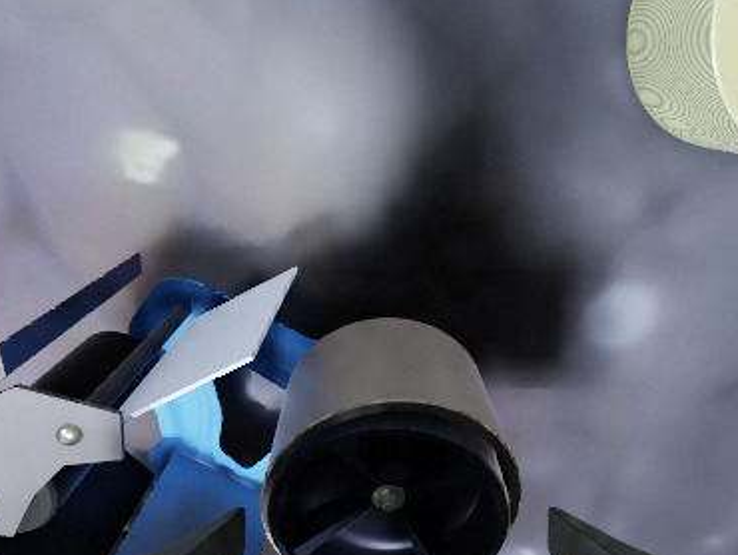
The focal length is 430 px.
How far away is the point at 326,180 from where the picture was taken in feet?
0.61

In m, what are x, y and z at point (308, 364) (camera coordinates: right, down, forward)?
(-0.022, 0.031, 0.168)

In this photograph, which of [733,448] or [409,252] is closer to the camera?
[409,252]

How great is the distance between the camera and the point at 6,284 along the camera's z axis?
8.43 inches

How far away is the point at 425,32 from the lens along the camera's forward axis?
0.16 m

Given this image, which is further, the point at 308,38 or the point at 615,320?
the point at 615,320

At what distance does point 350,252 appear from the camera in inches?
7.87

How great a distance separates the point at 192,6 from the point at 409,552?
21.9 cm

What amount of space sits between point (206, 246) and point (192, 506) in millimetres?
107

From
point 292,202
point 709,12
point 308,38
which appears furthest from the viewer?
point 292,202

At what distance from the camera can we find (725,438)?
237 millimetres

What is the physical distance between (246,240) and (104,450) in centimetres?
10.3

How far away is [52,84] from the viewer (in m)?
0.17

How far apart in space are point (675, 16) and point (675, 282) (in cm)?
12.1

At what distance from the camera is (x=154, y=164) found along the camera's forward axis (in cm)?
18.6

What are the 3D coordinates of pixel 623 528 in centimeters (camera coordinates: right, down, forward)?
(15.2, 14.5, 26.8)

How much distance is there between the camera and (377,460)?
0.501ft
